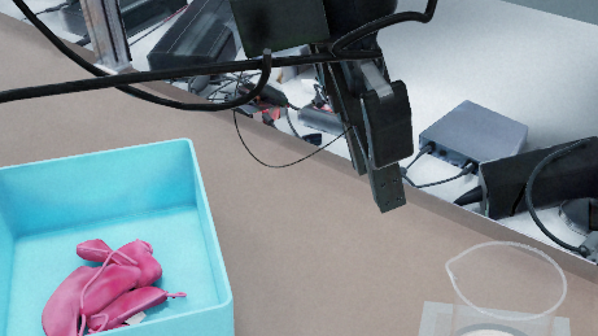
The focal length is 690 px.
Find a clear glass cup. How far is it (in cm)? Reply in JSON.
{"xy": [487, 323], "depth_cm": 47.1}
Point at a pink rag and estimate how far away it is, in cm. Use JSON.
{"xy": [86, 295], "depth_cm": 74.2}
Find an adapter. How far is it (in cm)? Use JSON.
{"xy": [588, 213], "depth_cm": 93.2}
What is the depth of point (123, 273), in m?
0.765
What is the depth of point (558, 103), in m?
1.208
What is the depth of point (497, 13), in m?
1.533
